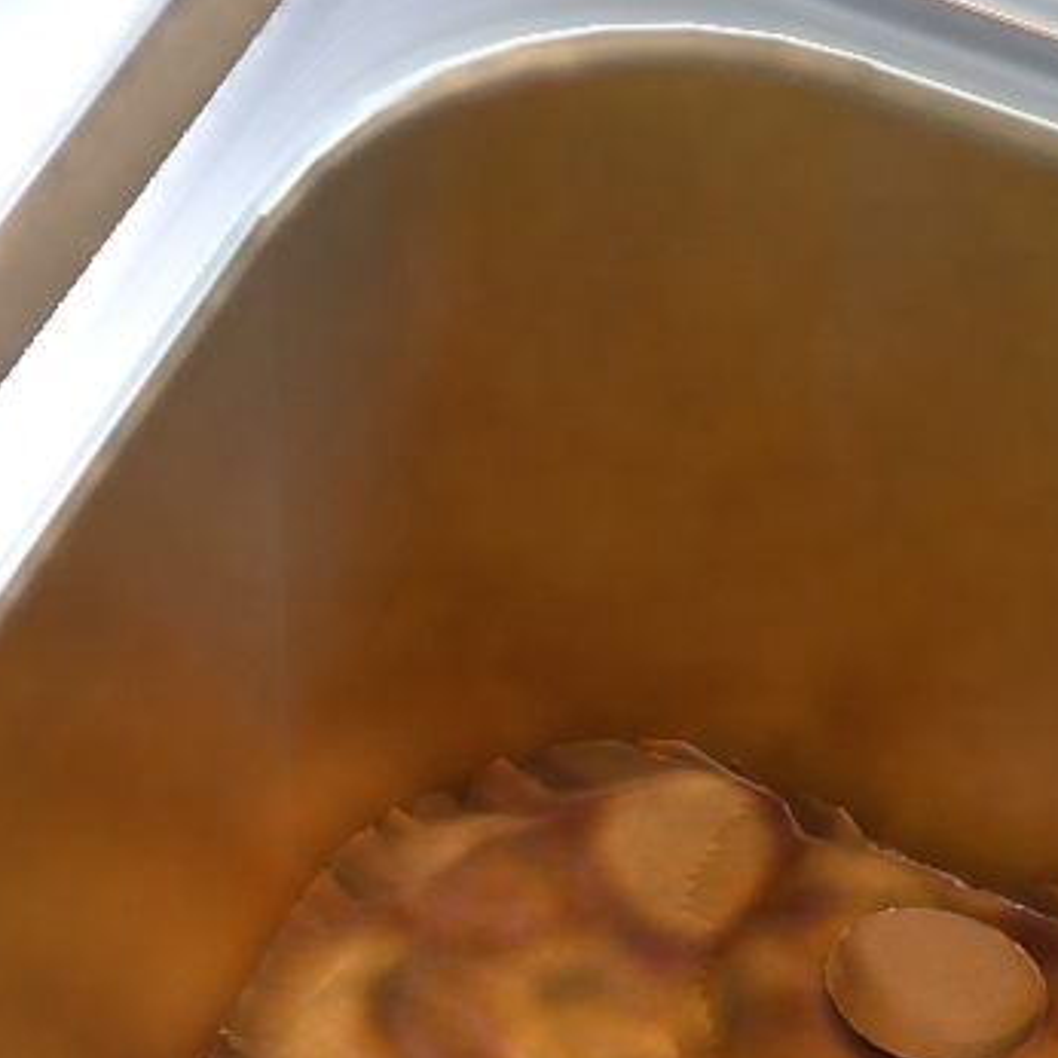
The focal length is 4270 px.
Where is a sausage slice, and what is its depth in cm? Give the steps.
Pixel: (970, 983)
Edges: (831, 953), (1042, 1023)
Size in pixels = sqrt((1042 - 831)^2 + (1023 - 953)^2) = 222 px
True size: about 2.8 cm
Distance = focal length * true size / size in pixels = 4270 * 2.8 / 222 = 53.9 cm
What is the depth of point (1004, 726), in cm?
53.4
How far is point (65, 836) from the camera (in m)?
0.452
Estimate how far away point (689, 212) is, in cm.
49.0
